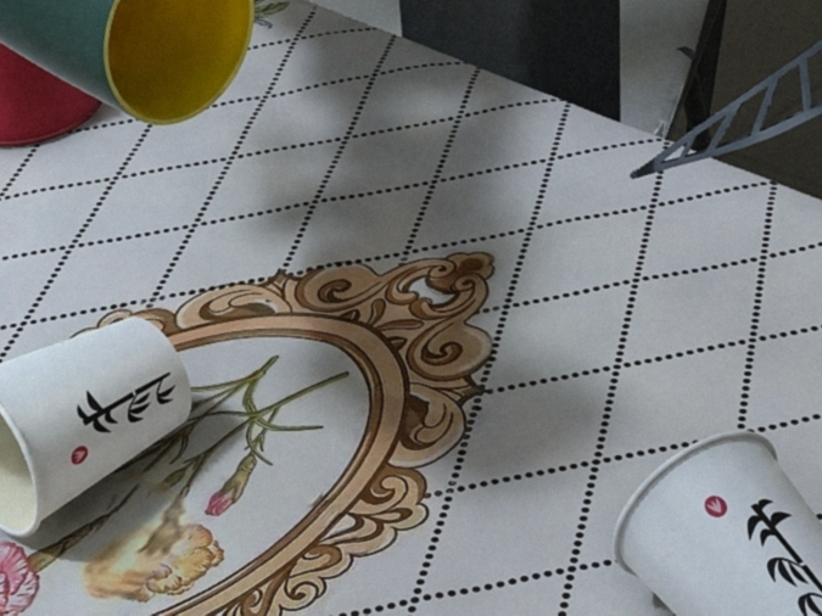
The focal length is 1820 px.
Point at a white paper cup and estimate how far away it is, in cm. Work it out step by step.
Pixel: (90, 399)
Edges: (22, 355), (109, 473)
Size in the image = sqrt((109 - 22)^2 + (473 - 355)^2) = 147 px
Real size: about 6.1 cm
Distance from the camera = focal length * real size / size in the image = 1820 * 6.1 / 147 = 75.5 cm
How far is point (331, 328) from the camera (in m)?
0.861
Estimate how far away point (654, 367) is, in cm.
81.8
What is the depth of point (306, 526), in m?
0.755
